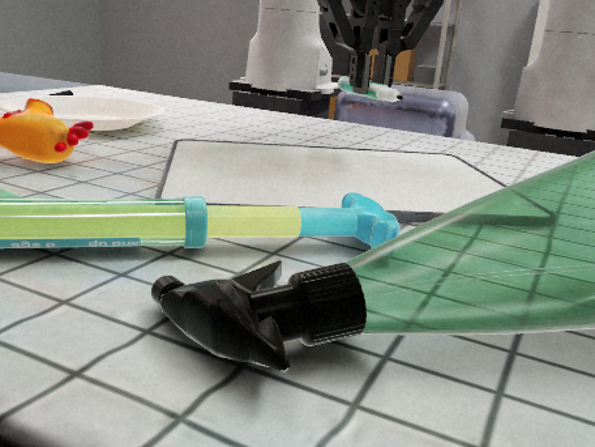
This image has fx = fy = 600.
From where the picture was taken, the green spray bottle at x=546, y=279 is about 24 centimeters away.
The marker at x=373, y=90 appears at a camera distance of 57 centimeters.
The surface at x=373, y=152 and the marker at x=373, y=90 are 8 centimeters apart.
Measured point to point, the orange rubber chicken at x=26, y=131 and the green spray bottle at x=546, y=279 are 41 centimeters apart.
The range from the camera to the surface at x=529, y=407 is 22 centimeters.
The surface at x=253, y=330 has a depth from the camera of 22 centimeters.
